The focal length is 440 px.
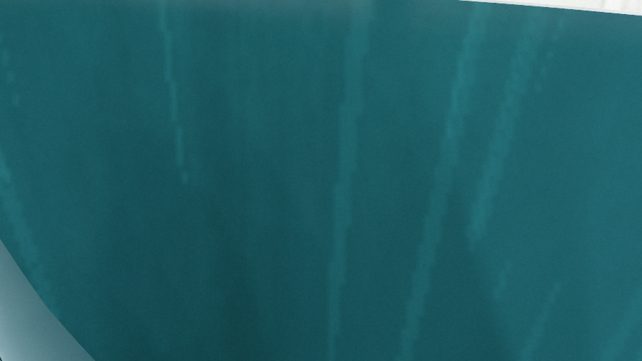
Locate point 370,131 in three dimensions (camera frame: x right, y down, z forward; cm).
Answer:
(1.0, -1.0, 8.9)

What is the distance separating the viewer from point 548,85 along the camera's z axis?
0.238 ft

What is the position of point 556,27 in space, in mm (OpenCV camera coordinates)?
(37, -24, 70)

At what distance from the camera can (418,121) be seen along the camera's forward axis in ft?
0.284

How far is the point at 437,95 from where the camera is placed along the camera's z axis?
3.30 inches

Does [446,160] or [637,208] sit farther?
[446,160]

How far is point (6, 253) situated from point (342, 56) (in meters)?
0.075

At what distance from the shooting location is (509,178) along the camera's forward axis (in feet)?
0.264

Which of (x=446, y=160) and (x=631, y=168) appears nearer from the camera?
(x=631, y=168)

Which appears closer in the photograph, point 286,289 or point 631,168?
point 631,168

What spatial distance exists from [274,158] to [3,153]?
51 millimetres

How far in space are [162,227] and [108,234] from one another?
0.012m

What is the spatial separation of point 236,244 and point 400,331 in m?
0.045

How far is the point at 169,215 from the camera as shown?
75 mm

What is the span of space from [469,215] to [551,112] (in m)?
0.025

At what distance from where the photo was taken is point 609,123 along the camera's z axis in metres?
0.066

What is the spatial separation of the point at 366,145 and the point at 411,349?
0.050 meters

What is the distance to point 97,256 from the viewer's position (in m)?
0.060

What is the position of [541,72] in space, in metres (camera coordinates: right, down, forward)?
(0.036, -0.018, 0.073)

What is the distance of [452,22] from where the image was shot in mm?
79

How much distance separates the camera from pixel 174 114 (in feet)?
0.233
